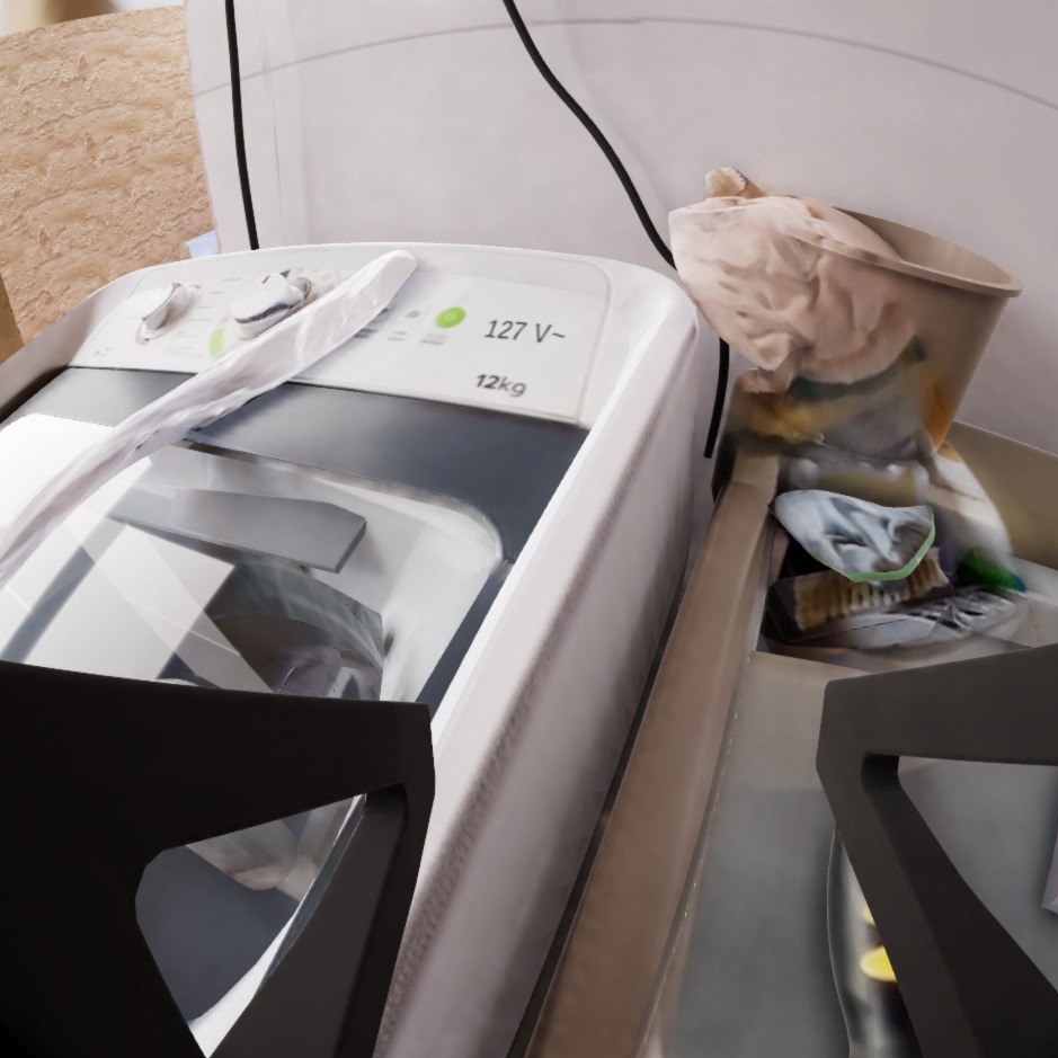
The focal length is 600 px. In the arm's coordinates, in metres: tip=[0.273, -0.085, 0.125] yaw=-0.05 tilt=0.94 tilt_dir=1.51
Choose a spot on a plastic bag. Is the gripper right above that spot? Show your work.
Plastic bag: pixel (388, 270)
Going straight down, the gripper lands at: (597, 919)
Error right in the picture ≈ -0.129 m
Error up in the picture ≈ 0.337 m
Picture right, in the arm's axes = (cos(yaw), sin(yaw)) = (cos(-0.05), sin(-0.05)) = (0.999, -0.050)
Picture up, in the arm's axes = (-sin(yaw), cos(yaw)) = (0.050, 0.999)
Move = error right × picture right + error up × picture up = -0.129 × (0.999, -0.050) + 0.337 × (0.050, 0.999) = (-0.112, 0.343) m
New position = tip + move = (0.273, -0.085) + (-0.112, 0.343) = (0.161, 0.258) m
Distance to move = √((-0.112)² + 0.343²) = 0.361 m
Lined up (within 0.02 m)? 0.361 ≥ 0.02, so no
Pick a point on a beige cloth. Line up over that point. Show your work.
Beige cloth: pixel (709, 243)
Going straight down, the gripper lands at: (597, 919)
Error right in the picture ≈ 0.052 m
Error up in the picture ≈ 0.234 m
Picture right, in the arm's axes = (cos(yaw), sin(yaw)) = (cos(-0.05), sin(-0.05)) = (0.999, -0.050)
Picture up, in the arm's axes = (-sin(yaw), cos(yaw)) = (0.050, 0.999)
Move = error right × picture right + error up × picture up = 0.052 × (0.999, -0.050) + 0.234 × (0.050, 0.999) = (0.064, 0.231) m
New position = tip + move = (0.273, -0.085) + (0.064, 0.231) = (0.337, 0.146) m
Distance to move = √(0.064² + 0.231²) = 0.240 m
Lined up to begin with (within 0.02 m)? 0.240 ≥ 0.02, so no
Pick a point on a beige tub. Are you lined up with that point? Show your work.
Beige tub: pixel (856, 401)
Going straight down, the gripper lands at: (597, 919)
Error right in the picture ≈ 0.131 m
Error up in the picture ≈ 0.207 m
Picture right, in the arm's axes = (cos(yaw), sin(yaw)) = (cos(-0.05), sin(-0.05)) = (0.999, -0.050)
Picture up, in the arm's axes = (-sin(yaw), cos(yaw)) = (0.050, 0.999)
Move = error right × picture right + error up × picture up = 0.131 × (0.999, -0.050) + 0.207 × (0.050, 0.999) = (0.141, 0.200) m
New position = tip + move = (0.273, -0.085) + (0.141, 0.200) = (0.414, 0.115) m
Distance to move = √(0.141² + 0.200²) = 0.245 m
Lined up (within 0.02 m)? 0.245 ≥ 0.02, so no
